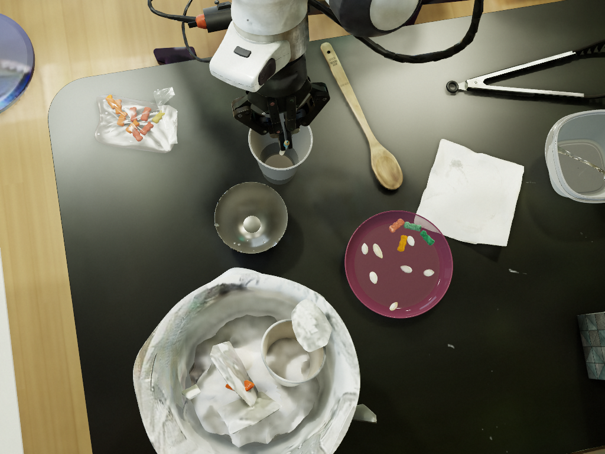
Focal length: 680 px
1. Could you tell me how far apart the wooden spoon located at [379, 161] and the clear candy packet located at [118, 129] really are? Answer in a sentence.
My estimate is 0.461 meters.
2. Hey, which is nearer the camera, the cup located at [320, 357] or the wooden spoon located at [379, 161]? Answer in a sentence.
The cup is closer to the camera.
3. What's the camera's distance to the purple plate located at [419, 297]? Tell me briefly.
Estimated at 1.173 meters.
